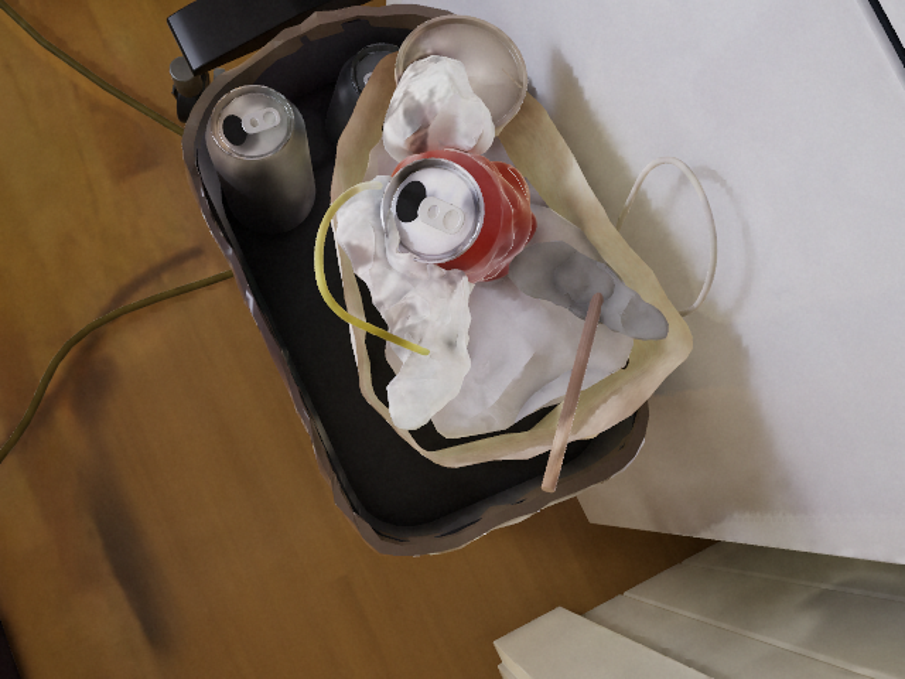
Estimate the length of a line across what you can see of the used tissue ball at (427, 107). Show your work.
Actual size ~ 5.5 cm
Opposite edges: (387, 111), (483, 102)
Size in the image = sqrt((483 - 387)**2 + (111 - 102)**2) = 96 px
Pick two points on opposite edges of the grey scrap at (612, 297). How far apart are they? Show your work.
Actual size ~ 9.0 cm
Opposite edges: (516, 255), (668, 322)
Size in the image = sqrt((668 - 516)**2 + (322 - 255)**2) = 166 px
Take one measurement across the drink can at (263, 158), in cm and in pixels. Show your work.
Actual size ~ 6.3 cm
Opposite edges: (217, 174), (308, 144)
Size in the image = sqrt((308 - 217)**2 + (174 - 144)**2) = 96 px
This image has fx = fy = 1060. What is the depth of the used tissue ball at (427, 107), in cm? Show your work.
Depth = focal length * actual size / size in the image = 1060 * 5.5 / 96 = 60.7 cm
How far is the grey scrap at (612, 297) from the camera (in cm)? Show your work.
Depth = focal length * actual size / size in the image = 1060 * 9.0 / 166 = 57.5 cm
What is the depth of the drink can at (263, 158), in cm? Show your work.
Depth = focal length * actual size / size in the image = 1060 * 6.3 / 96 = 69.6 cm
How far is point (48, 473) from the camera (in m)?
1.186
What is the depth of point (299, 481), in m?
1.209
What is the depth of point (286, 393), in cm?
122.4
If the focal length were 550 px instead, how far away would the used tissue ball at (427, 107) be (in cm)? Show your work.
Depth = focal length * actual size / size in the image = 550 * 5.5 / 96 = 31.5 cm
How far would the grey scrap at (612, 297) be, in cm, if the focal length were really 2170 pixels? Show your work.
Depth = focal length * actual size / size in the image = 2170 * 9.0 / 166 = 117.7 cm
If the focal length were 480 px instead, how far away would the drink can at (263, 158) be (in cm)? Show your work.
Depth = focal length * actual size / size in the image = 480 * 6.3 / 96 = 31.5 cm
